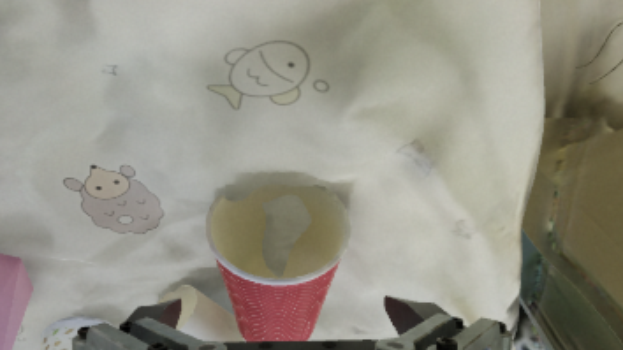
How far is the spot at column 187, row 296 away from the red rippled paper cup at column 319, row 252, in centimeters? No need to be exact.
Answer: 11
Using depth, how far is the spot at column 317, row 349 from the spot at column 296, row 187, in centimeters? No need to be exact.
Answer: 17
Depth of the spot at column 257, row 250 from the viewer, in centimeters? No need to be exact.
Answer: 33
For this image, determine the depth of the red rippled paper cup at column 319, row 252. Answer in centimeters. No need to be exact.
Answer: 32
